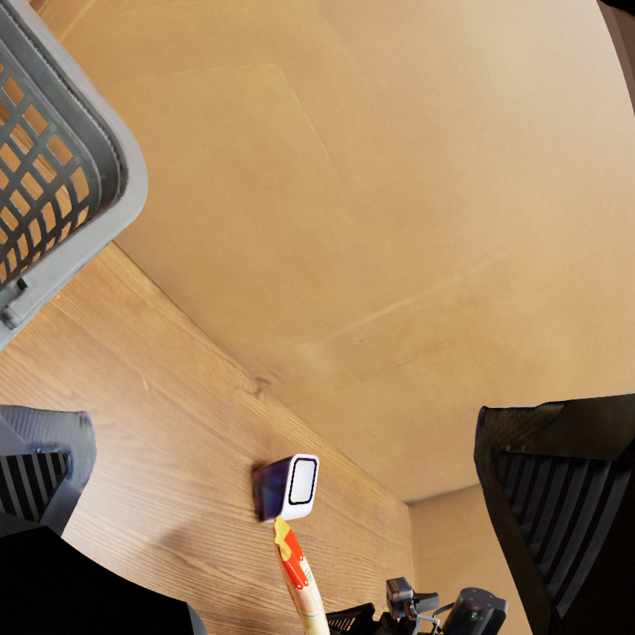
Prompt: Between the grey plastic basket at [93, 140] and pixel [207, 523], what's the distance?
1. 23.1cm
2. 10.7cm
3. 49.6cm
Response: 3.

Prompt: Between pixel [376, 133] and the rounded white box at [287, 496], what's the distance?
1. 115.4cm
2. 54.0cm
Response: 2.

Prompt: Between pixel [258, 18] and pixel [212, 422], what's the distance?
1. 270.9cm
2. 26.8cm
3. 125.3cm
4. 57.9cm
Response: 4.

